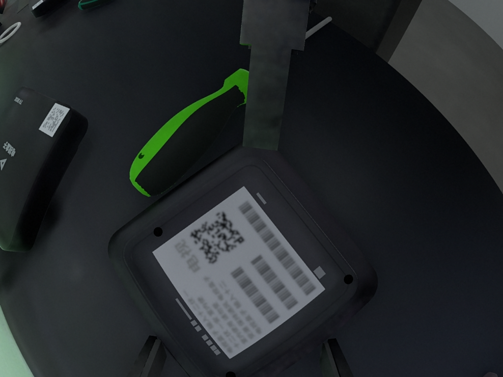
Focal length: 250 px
**For a straight-on approach to the screwdriver at <170, 141>, what lateral and vertical repositioning does the gripper need first? (Unit: cm)**
Approximately 3.8 cm to the left and 10.0 cm up.

**Move the jaws to point at the black box at <249, 214>: how far each way? (Unit: cm)**
I'd say 0.4 cm to the right and 6.8 cm up.

**If we only count the gripper's forward direction, how far is the screwdriver at <170, 141> from the fingertips? (Unit: cm)**
Something like 4.3 cm.

**How deep is the black box at <249, 214> relative to the fingertips, in the gripper's pointing direction? (Unit: cm)**
Roughly 2.0 cm.

